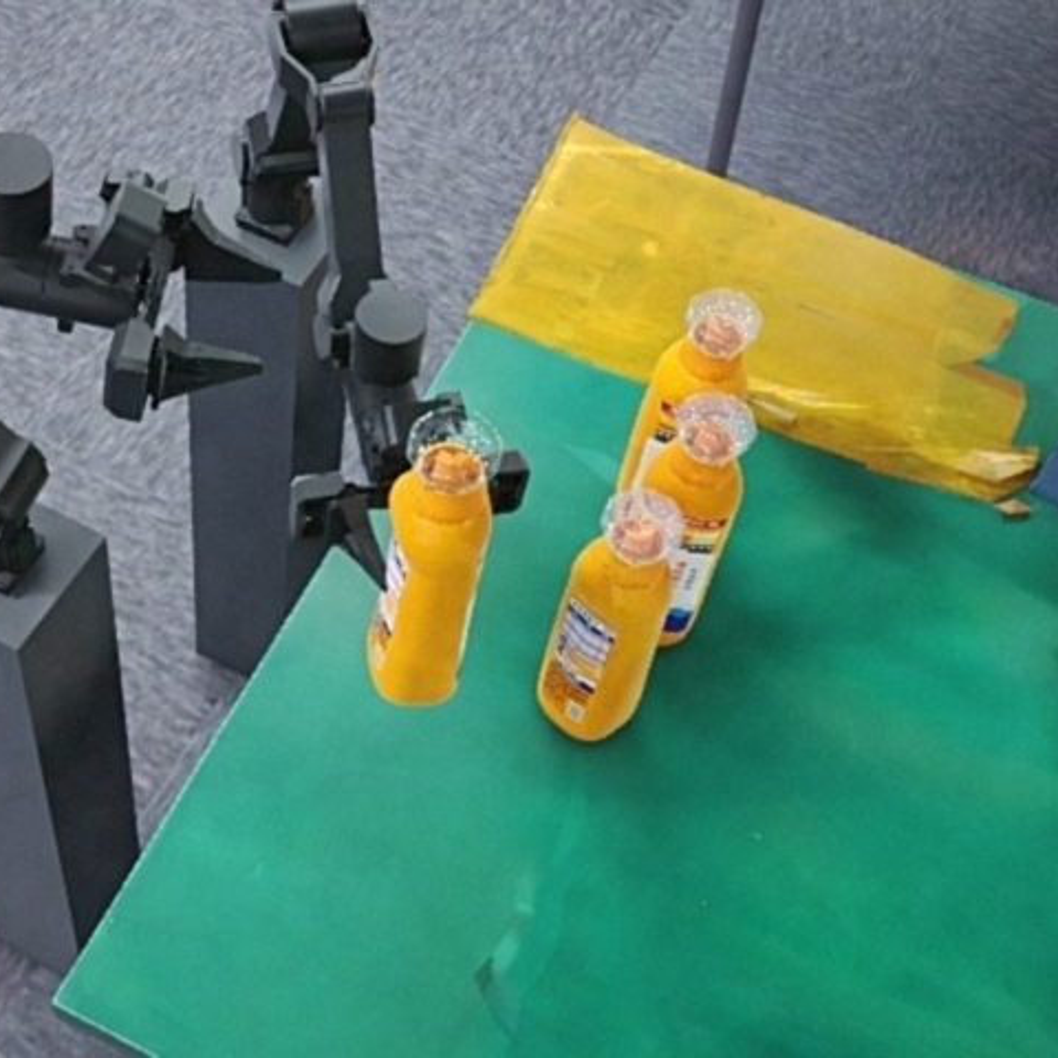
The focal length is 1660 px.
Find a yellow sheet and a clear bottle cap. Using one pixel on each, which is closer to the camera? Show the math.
Yellow sheet: pixel (847, 358), depth: about 179.8 cm
Clear bottle cap: pixel (721, 309), depth: about 142.3 cm
Compare the depths: 142.3 < 179.8
Answer: clear bottle cap
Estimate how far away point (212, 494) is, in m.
2.065
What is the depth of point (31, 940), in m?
2.059
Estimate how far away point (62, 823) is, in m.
1.736
